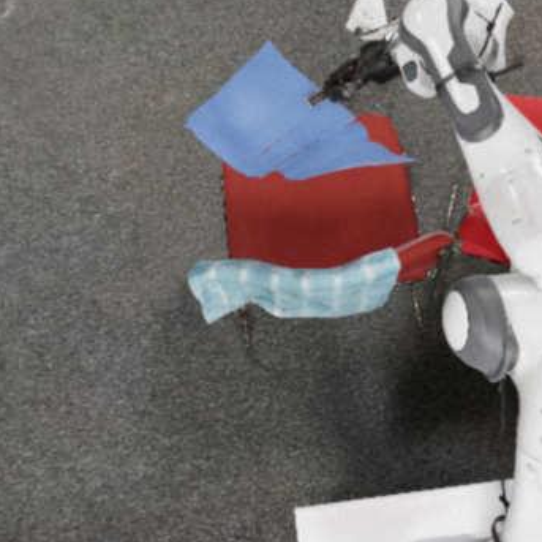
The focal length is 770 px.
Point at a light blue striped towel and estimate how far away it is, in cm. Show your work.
Location: (245, 285)
Edge pixels: (194, 294), (396, 280)
Apparent size = sqrt((396 - 194)^2 + (294 - 280)^2) = 202 px
Real size: about 37.7 cm
Distance from the camera = focal length * real size / apparent size = 770 * 37.7 / 202 = 143.7 cm
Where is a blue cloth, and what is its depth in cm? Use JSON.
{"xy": [271, 79], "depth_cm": 130.1}
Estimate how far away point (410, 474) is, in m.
1.93
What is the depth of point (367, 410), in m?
2.01
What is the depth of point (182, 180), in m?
2.36
